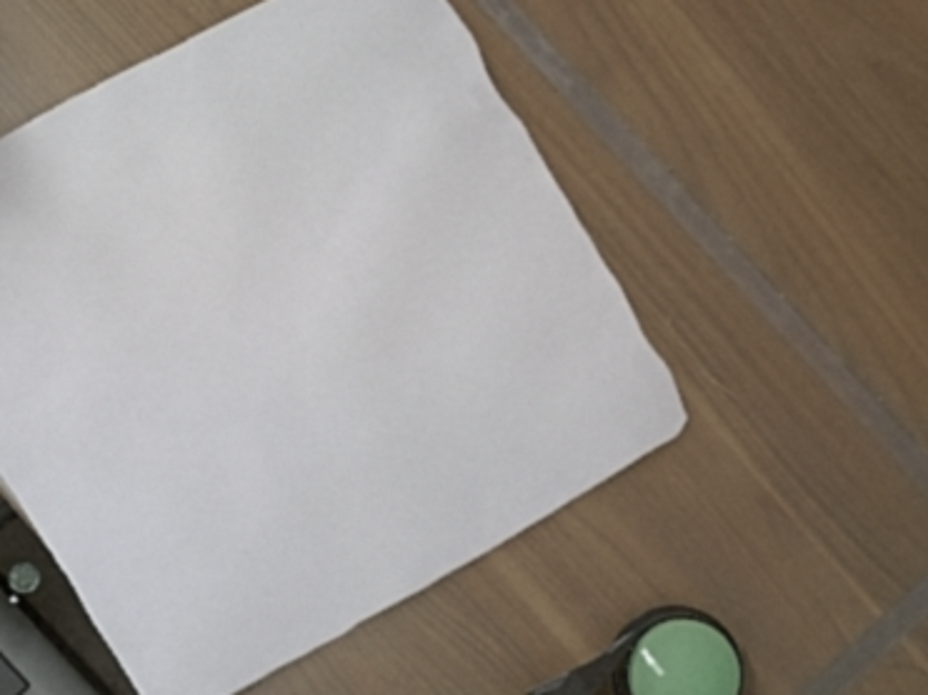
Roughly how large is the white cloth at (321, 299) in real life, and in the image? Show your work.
Actual size ≈ 41.8 cm
Opposite edges: (6, 482), (547, 169)
Size in pixels = sqrt((547 - 6)^2 + (482 - 169)^2) = 625 px
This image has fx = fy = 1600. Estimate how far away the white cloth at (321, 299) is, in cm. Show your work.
Distance from the camera = focal length * actual size / size in pixels = 1600 * 41.8 / 625 = 107.0 cm
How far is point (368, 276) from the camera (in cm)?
106.9
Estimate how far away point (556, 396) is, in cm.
107.4
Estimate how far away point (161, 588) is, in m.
1.043
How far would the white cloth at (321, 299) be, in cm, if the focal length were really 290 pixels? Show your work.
Distance from the camera = focal length * actual size / size in pixels = 290 * 41.8 / 625 = 19.4 cm
